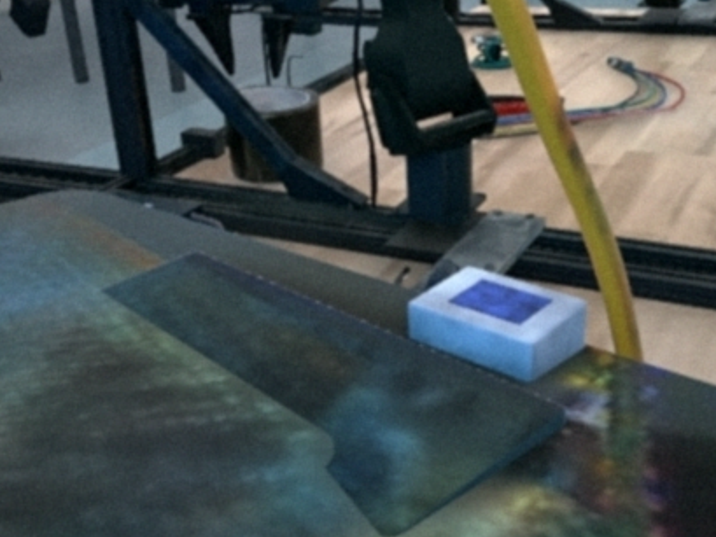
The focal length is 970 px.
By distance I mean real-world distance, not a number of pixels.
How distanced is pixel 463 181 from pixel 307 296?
0.459m

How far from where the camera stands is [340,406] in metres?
0.296

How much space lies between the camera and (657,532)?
24.6cm

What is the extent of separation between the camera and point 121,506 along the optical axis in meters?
0.250

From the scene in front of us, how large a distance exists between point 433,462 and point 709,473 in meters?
0.077

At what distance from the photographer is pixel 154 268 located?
0.396 m

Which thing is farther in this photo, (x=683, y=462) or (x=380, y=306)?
(x=380, y=306)

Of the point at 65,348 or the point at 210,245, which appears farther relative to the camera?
the point at 210,245

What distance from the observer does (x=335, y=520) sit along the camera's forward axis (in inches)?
9.72

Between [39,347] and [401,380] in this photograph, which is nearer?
[401,380]

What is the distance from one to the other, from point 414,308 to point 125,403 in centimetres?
10.4

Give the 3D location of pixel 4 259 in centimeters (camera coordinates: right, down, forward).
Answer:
(-15.3, -0.4, 41.3)

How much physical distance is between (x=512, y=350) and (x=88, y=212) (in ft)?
0.803

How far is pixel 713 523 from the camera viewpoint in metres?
0.250

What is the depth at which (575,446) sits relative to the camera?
279 millimetres

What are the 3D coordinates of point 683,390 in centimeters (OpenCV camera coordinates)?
(10.4, 3.9, 31.1)

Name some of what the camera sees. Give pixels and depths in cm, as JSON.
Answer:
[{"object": "dark flat panel", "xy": [379, 404], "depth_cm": 29.5}, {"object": "small white box", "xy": [552, 319], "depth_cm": 32.2}]

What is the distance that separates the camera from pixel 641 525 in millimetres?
248
